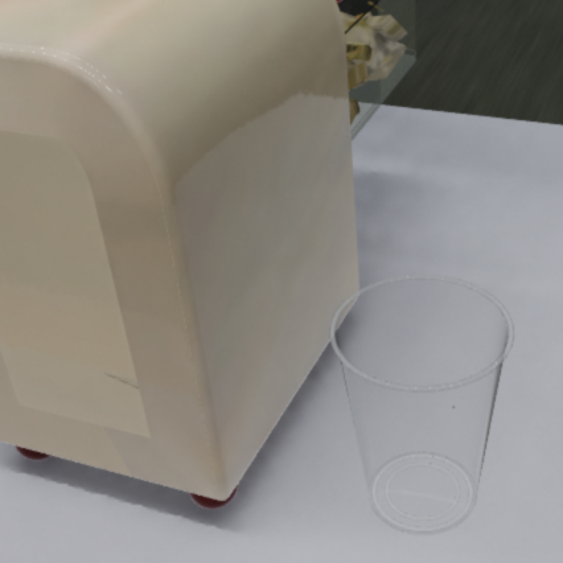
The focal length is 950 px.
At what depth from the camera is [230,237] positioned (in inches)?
14.03

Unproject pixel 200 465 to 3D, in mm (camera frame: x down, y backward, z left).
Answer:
(74, -388, 33)

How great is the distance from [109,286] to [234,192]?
0.057 meters

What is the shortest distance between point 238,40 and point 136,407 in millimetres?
149

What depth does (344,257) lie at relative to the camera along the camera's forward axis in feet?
1.548

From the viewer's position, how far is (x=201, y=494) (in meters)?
0.399

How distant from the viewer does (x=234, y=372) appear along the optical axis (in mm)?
381

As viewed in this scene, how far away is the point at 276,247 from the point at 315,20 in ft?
0.321

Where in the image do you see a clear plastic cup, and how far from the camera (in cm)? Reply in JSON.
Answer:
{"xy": [415, 391], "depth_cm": 33.7}

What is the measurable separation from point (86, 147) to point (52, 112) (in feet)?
0.050

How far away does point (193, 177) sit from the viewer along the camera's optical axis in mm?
324

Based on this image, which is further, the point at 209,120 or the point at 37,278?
the point at 37,278

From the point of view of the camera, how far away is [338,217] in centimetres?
45.5

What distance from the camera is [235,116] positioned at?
0.345 m

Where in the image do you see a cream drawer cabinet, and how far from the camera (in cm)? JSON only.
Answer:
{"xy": [147, 274], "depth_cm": 33.6}

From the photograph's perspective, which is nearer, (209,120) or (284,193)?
(209,120)

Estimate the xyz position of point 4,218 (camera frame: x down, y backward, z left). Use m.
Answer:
(-0.023, -0.351, 0.100)

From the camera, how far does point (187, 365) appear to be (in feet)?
1.167

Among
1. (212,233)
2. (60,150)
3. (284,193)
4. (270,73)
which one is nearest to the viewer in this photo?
(60,150)
